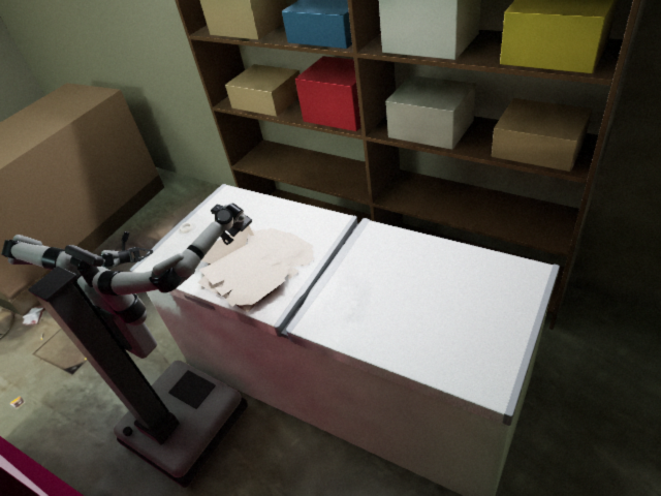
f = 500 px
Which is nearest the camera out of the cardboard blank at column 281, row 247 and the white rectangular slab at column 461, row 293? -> The white rectangular slab
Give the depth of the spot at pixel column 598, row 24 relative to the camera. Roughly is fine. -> 6 ft
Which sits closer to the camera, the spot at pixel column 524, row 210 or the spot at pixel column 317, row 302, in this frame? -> The spot at pixel column 317, row 302
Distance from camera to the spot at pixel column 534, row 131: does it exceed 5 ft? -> Yes
